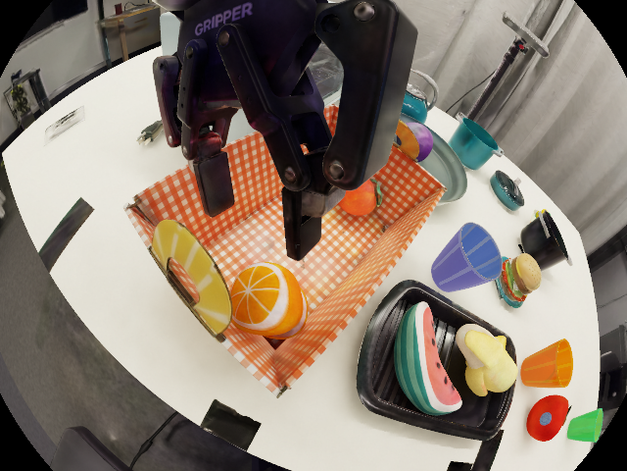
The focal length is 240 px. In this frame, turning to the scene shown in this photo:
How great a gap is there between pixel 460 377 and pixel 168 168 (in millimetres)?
489

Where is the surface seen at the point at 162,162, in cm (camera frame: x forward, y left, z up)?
(30.1, 22.6, 10.9)

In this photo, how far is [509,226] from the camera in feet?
1.366

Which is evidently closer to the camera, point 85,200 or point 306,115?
point 306,115

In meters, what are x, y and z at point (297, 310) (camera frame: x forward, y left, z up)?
(0.154, 0.011, -0.049)

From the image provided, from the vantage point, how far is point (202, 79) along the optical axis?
0.278 feet

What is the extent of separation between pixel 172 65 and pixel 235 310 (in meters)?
0.159

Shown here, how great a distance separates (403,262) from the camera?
301 mm

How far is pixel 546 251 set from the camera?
31.4cm

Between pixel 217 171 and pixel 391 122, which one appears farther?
pixel 217 171

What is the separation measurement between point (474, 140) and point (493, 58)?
0.788 metres

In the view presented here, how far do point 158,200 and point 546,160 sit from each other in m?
1.632

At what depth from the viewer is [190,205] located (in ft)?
0.661

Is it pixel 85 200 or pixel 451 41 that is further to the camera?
pixel 451 41

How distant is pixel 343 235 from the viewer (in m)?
0.292

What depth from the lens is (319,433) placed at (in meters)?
0.180

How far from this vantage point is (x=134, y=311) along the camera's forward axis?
19.7 cm

